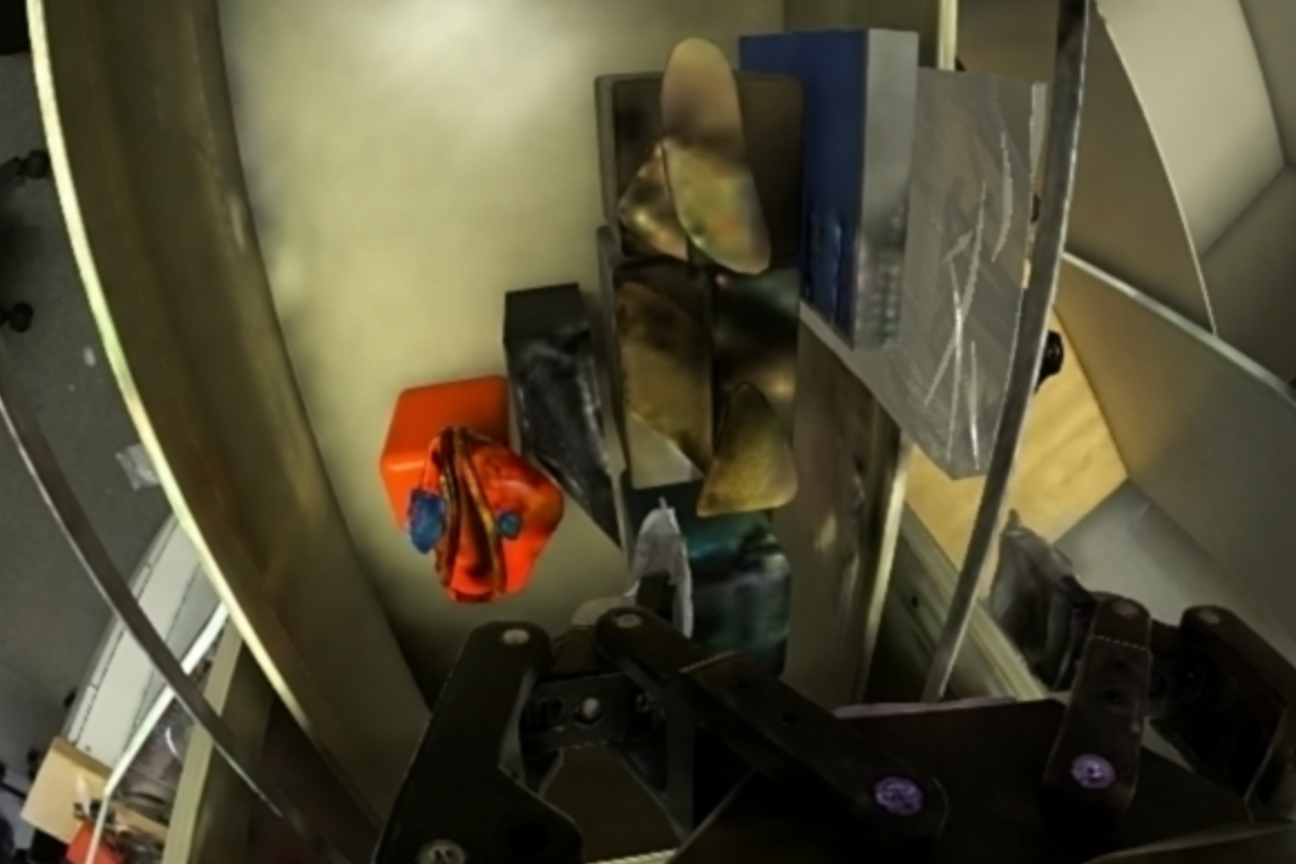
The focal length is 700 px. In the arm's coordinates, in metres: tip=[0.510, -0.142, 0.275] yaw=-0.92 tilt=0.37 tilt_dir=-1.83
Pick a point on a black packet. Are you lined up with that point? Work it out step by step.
Black packet: pixel (570, 436)
Where the gripper would land: (679, 291)
Gap right in the picture ~ -0.060 m
Gap up in the picture ~ -0.059 m
Picture right, in the arm's axes = (cos(yaw), sin(yaw)) = (cos(-0.92), sin(-0.92)) = (0.606, -0.796)
Picture up, in the arm's axes = (-sin(yaw), cos(yaw)) = (0.796, 0.606)
Move = gap right * picture right + gap up * picture up = -0.060 * (0.606, -0.796) + (-0.059) * (0.796, 0.606) = (-0.083, 0.012) m
New position = tip + move = (0.510, -0.142) + (-0.083, 0.012) = (0.427, -0.130) m
Distance to move = sqrt((-0.083)**2 + 0.012**2) = 0.084 m
Lined up (within 0.02 m)? 0.084 >= 0.02, so no
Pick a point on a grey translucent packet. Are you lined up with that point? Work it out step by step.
Grey translucent packet: pixel (950, 315)
Where the gripper would land: (679, 291)
Gap right in the picture ~ 0.078 m
Gap up in the picture ~ 0.025 m (as if seen from straight overhead; perspective puts the point's pixel below the landing spot)
Picture right, in the arm's axes = (cos(yaw), sin(yaw)) = (cos(-0.92), sin(-0.92)) = (0.606, -0.796)
Picture up, in the arm's axes = (-sin(yaw), cos(yaw)) = (0.796, 0.606)
Move = gap right * picture right + gap up * picture up = 0.078 * (0.606, -0.796) + 0.025 * (0.796, 0.606) = (0.067, -0.047) m
New position = tip + move = (0.510, -0.142) + (0.067, -0.047) = (0.577, -0.189) m
Distance to move = sqrt(0.067**2 + (-0.047)**2) = 0.082 m
Lined up (within 0.02 m)? 0.082 >= 0.02, so no
